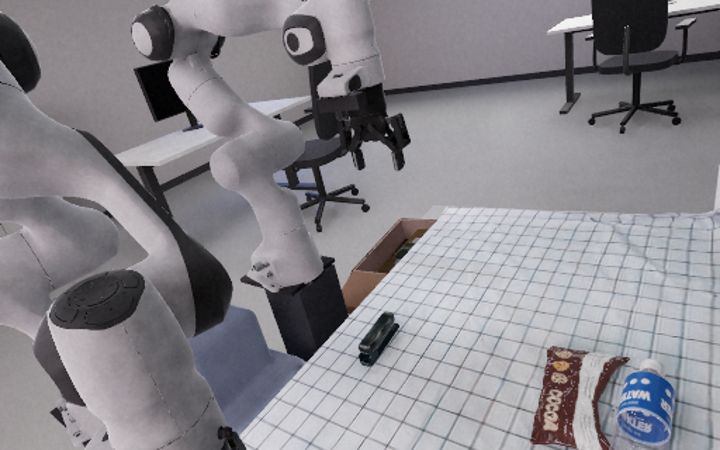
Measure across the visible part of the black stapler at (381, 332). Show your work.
Physical span ≈ 11.3 cm
Edge pixels: (360, 362), (394, 316)
Span in pixels = √((394 − 360)² + (362 − 316)²) = 57 px
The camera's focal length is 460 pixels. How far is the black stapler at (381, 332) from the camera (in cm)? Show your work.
Depth = focal length × physical span / span in pixels = 460 × 11.3 / 57 = 91.2 cm
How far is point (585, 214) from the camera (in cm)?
118.2
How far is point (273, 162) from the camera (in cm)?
105.6
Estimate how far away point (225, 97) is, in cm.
105.6
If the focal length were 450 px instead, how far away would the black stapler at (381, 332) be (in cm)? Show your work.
Depth = focal length × physical span / span in pixels = 450 × 11.3 / 57 = 89.2 cm
